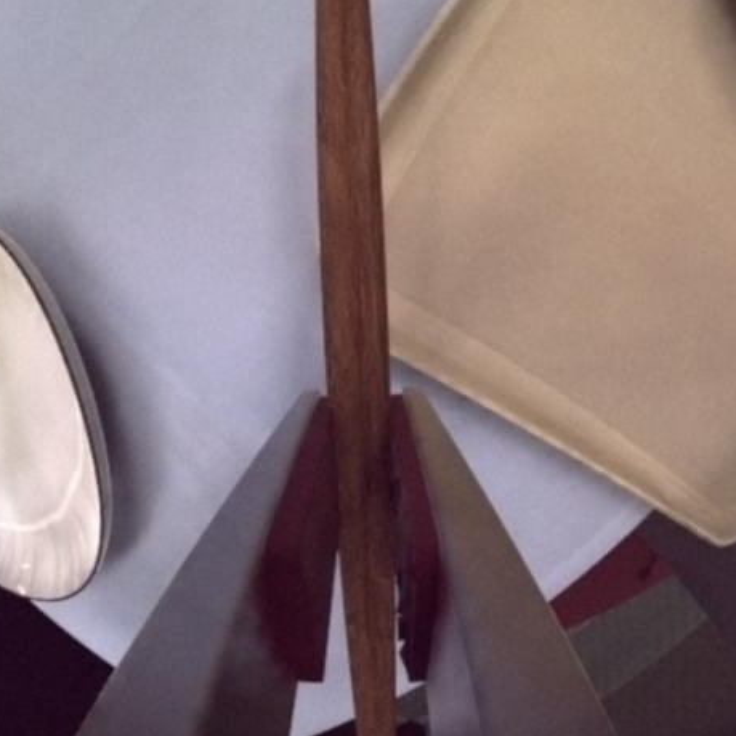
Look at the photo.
- Ranking the brown wooden chopstick at <382, 582> and the cream plate at <31, 473> by distance from the camera, which comes out farther? Answer in JSON.
- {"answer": "cream plate"}
- Ranking point <651, 47> and point <731, 541> by distance from the camera, which comes out farther? Answer in JSON.
- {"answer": "point <731, 541>"}
- how far the brown wooden chopstick at <382, 582> from the cream plate at <31, 473>
[m] Answer in JSON.
- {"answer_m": 0.174}
- How far would I have to move to get from point <731, 541> to point <703, 438> in a straight line? [m] Answer in JSON.
- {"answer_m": 0.072}
- What's the distance from my viewpoint to point <496, 244>? [m] Answer in JSON.
- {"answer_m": 0.123}
- Depth to point <528, 406>, please. [m] Answer in JSON.
- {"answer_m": 0.132}
